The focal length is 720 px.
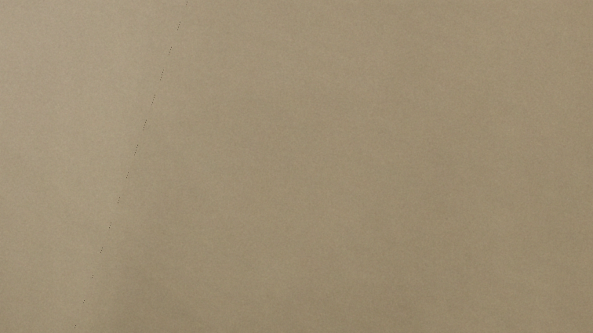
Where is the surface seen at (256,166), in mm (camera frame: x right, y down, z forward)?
(-5, 0, 83)

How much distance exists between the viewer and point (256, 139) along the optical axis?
0.272 feet

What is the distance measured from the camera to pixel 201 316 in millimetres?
86

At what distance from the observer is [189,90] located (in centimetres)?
8.2

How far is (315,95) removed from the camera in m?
0.08

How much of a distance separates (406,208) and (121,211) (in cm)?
3.3

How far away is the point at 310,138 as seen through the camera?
0.08m

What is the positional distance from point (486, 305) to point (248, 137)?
3.5 centimetres

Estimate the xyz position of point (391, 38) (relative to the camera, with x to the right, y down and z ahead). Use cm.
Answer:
(1.1, -1.4, 8.1)

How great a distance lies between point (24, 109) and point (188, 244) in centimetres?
2.4

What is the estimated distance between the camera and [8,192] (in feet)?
0.27

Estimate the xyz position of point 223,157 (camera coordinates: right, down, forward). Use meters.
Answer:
(-0.008, -0.001, 0.083)

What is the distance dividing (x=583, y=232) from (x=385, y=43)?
0.107ft

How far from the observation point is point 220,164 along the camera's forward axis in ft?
0.27

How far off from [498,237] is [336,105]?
25mm

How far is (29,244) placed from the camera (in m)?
0.08

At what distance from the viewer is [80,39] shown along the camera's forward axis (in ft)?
0.26

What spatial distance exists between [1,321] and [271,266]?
1.30 inches
